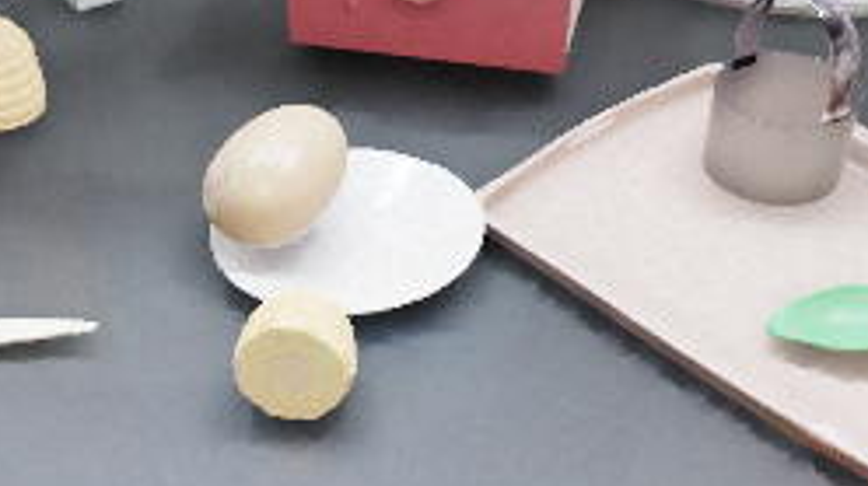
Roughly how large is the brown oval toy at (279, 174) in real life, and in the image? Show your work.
Real span ≈ 5.9 cm
Opposite edges: (221, 233), (335, 119)
Apparent span = √((335 - 221)² + (233 - 119)²) = 161 px
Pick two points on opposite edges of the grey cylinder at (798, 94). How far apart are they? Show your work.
Real span ≈ 5.4 cm
Opposite edges: (718, 73), (859, 111)
Apparent span = √((859 - 718)² + (111 - 73)²) = 146 px
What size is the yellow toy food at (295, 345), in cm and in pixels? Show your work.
Real span ≈ 4.1 cm
Opposite edges: (295, 291), (295, 418)
Apparent span = 418 - 291 = 127 px
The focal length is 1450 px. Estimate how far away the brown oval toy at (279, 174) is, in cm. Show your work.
Distance = focal length × real span / apparent span = 1450 × 5.9 / 161 = 53.1 cm
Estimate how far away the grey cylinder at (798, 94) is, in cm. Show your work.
Distance = focal length × real span / apparent span = 1450 × 5.4 / 146 = 53.6 cm
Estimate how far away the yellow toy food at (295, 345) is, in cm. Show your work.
Distance = focal length × real span / apparent span = 1450 × 4.1 / 127 = 46.8 cm
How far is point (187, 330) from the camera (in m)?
0.50
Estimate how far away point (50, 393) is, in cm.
47.5
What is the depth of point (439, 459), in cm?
45.4
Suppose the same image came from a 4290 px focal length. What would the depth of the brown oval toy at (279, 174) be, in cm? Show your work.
Distance = focal length × real span / apparent span = 4290 × 5.9 / 161 = 157.2 cm
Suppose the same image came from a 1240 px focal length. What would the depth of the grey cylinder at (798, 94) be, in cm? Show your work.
Distance = focal length × real span / apparent span = 1240 × 5.4 / 146 = 45.9 cm
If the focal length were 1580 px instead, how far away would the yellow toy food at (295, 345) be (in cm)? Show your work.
Distance = focal length × real span / apparent span = 1580 × 4.1 / 127 = 51.0 cm
